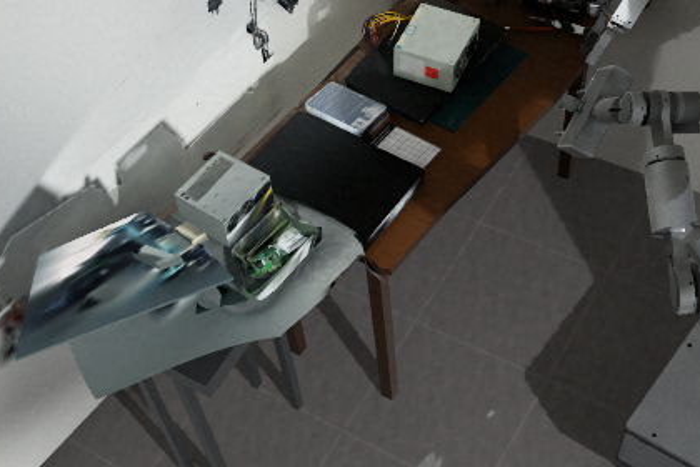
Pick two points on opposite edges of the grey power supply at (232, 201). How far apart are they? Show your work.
True size ≈ 15.9 cm
Opposite edges: (195, 173), (256, 220)
Size in pixels = √((256 − 195)² + (220 − 173)²) = 77 px
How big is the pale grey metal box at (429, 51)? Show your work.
True size ≈ 17.9 cm
Opposite edges: (417, 81), (447, 10)
Size in pixels = √((447 − 417)² + (81 − 10)²) = 77 px
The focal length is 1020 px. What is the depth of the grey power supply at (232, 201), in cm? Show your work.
Depth = focal length × true size ÷ size in pixels = 1020 × 15.9 ÷ 77 = 210.6 cm
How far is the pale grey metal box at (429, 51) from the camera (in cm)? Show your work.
Depth = focal length × true size ÷ size in pixels = 1020 × 17.9 ÷ 77 = 237.1 cm
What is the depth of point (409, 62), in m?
2.36
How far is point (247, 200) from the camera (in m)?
2.07
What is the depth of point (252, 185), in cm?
208.3
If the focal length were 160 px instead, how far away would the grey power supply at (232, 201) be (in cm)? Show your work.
Depth = focal length × true size ÷ size in pixels = 160 × 15.9 ÷ 77 = 33.0 cm
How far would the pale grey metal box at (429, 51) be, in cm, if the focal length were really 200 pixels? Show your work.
Depth = focal length × true size ÷ size in pixels = 200 × 17.9 ÷ 77 = 46.5 cm
